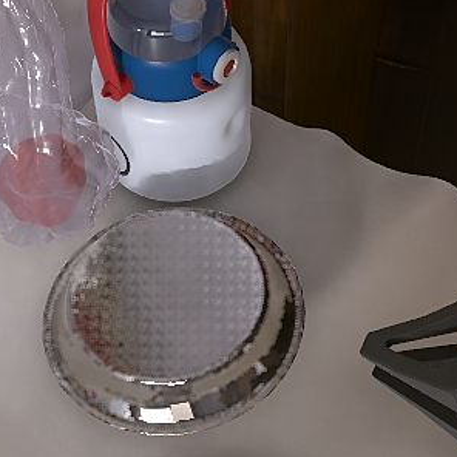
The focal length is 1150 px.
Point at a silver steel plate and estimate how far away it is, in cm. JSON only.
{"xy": [170, 331], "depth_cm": 66.2}
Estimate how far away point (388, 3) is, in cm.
97.4
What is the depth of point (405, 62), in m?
1.054
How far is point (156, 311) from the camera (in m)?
0.671
